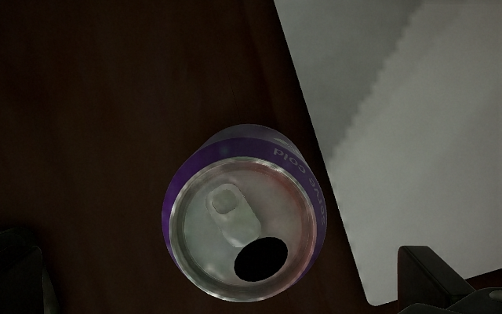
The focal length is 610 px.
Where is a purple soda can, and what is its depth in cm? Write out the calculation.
Position in the image: (214, 217)
Endpoints: (185, 275), (305, 160)
Size in the image = √((305 − 185)² + (275 − 160)²) = 166 px
Actual size ≈ 6.3 cm
Depth = focal length × actual size ÷ size in the image = 610 × 6.3 ÷ 166 = 23.2 cm
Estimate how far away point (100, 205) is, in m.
0.348
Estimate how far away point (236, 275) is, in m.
0.228
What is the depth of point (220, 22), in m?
0.335
